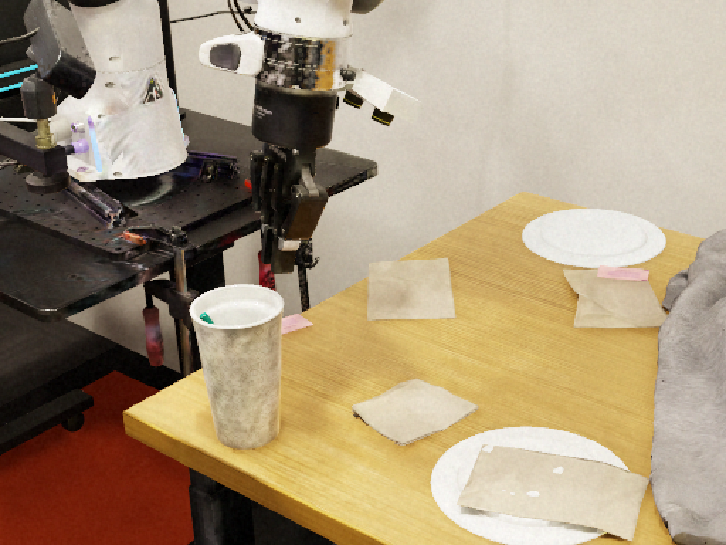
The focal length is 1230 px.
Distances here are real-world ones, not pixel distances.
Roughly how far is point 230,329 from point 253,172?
155 millimetres

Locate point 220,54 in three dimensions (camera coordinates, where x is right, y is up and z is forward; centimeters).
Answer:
(-12.7, 19.3, 109.7)

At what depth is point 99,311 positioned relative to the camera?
303.8 centimetres

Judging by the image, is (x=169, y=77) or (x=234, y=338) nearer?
(x=234, y=338)

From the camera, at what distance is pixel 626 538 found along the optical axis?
1079 mm

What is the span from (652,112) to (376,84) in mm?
813

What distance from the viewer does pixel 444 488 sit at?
45.38 inches

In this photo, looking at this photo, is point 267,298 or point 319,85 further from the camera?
point 267,298

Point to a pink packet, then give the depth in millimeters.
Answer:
(618, 276), 1540 millimeters

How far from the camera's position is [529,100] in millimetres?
1950

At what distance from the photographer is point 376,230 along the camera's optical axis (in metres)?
2.287

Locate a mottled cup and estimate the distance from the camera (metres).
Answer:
(253, 341), 1.163 metres

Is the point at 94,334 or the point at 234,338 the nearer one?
the point at 234,338

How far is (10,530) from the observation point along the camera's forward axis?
2383 mm

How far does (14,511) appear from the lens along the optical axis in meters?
2.435

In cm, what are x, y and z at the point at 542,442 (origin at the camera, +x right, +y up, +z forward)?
(17.5, -16.5, 120.3)

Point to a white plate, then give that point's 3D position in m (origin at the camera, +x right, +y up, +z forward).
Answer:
(454, 473), at (0.087, -0.191, 1.173)

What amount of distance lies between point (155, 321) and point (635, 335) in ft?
2.014

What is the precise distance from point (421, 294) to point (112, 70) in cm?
49.4

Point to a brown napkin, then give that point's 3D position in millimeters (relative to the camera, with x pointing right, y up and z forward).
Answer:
[584,496], at (202, -203, 1122)

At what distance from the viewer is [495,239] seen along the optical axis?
5.451 ft
